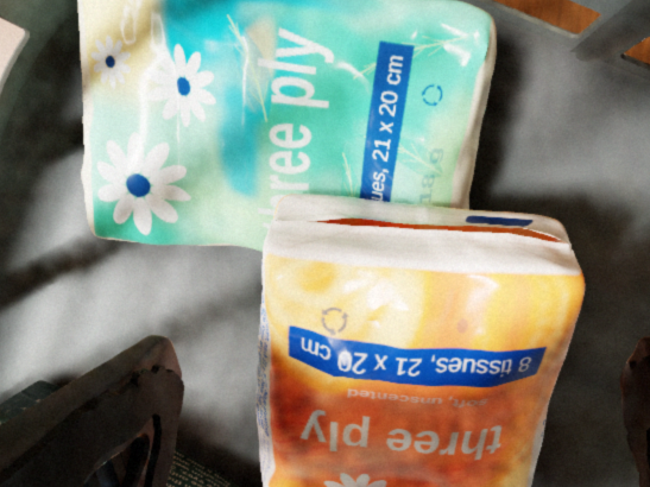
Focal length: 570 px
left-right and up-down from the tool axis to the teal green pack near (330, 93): Left: 0.012 metres and up: 0.038 metres.
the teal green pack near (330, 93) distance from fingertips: 0.049 metres.
